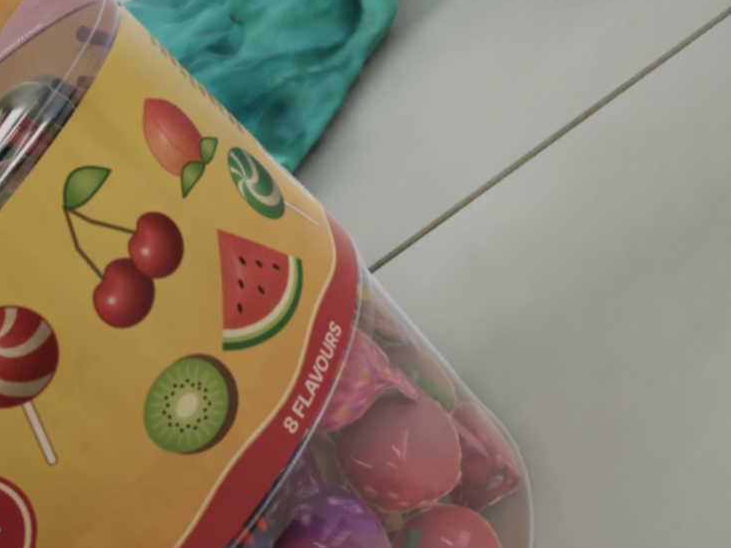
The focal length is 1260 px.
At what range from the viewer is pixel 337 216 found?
52.4 centimetres

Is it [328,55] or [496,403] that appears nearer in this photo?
[496,403]

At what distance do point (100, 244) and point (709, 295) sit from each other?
172mm

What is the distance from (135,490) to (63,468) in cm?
1.4

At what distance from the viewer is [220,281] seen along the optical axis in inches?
9.64

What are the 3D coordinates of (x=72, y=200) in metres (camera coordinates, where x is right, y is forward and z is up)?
(-0.052, 0.226, 0.013)

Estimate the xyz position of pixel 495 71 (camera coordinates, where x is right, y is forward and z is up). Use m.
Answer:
(0.054, 0.514, 0.083)

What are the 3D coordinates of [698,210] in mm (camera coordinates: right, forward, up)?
(96, 358, 18)

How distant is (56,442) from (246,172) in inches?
2.82

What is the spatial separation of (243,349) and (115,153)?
0.045 m

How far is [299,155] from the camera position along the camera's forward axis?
1.880 ft

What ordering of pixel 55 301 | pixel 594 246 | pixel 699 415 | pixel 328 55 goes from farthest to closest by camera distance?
pixel 328 55 → pixel 594 246 → pixel 699 415 → pixel 55 301

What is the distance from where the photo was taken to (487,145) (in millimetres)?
474

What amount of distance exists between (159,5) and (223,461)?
47.8 cm

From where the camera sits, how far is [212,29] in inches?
24.59

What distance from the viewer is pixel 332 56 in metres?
0.606

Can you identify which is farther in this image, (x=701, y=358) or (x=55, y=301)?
(x=701, y=358)

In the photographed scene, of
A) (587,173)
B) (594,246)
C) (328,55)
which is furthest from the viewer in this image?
(328,55)

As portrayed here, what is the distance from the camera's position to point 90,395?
0.745 ft

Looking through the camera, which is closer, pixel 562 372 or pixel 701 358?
pixel 701 358

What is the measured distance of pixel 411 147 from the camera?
52.0 centimetres

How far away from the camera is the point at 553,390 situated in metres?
0.348

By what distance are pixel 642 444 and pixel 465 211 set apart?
16.1 cm
